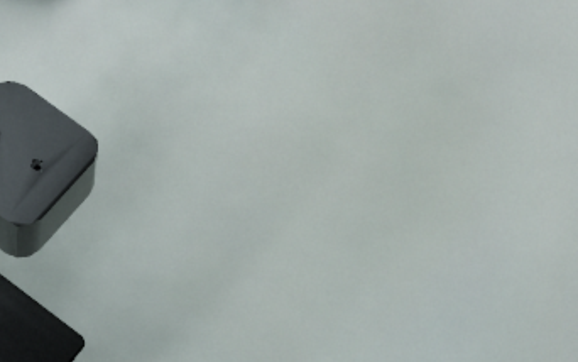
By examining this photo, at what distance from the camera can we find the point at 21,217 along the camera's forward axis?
0.393 meters

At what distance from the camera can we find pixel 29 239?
403 mm

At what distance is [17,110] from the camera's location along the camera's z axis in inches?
16.23

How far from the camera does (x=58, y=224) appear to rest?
419 mm

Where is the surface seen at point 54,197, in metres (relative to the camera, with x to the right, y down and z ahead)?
(-0.083, 0.006, 0.400)

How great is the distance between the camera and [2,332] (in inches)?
21.67

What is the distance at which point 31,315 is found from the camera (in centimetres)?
55.9

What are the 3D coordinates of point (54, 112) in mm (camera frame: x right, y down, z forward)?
(-87, -25, 415)

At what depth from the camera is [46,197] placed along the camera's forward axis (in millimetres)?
399

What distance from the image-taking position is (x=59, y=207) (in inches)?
16.01

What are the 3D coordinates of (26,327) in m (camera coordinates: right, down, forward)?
(-0.130, 0.072, 0.554)

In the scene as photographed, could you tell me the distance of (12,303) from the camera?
1.834ft
